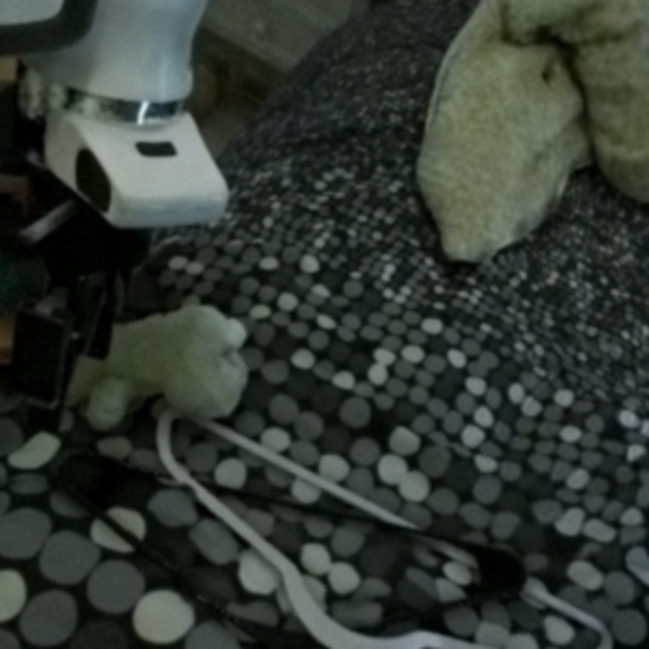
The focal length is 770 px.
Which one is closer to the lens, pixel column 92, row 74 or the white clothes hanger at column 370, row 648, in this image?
pixel column 92, row 74
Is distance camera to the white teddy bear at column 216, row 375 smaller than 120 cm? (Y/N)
Y
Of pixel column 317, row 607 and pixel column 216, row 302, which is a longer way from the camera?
pixel column 216, row 302
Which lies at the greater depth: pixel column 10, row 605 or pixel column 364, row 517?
pixel column 364, row 517
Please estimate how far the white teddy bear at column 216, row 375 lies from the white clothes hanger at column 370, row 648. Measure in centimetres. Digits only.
25.7
